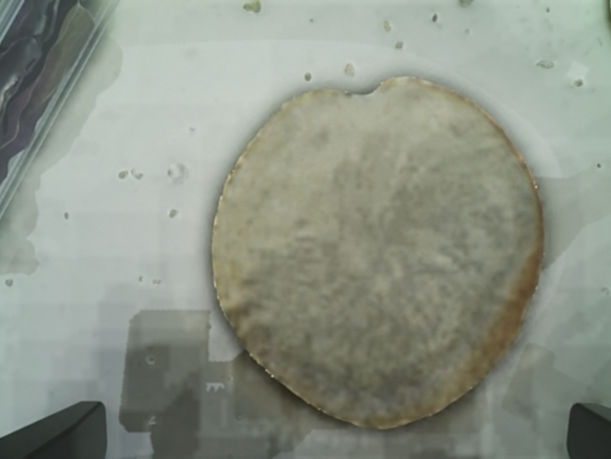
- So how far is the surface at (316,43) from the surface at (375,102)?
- 30 millimetres
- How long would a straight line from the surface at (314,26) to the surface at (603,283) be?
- 117 millimetres
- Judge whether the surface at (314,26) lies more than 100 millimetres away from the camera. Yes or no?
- yes
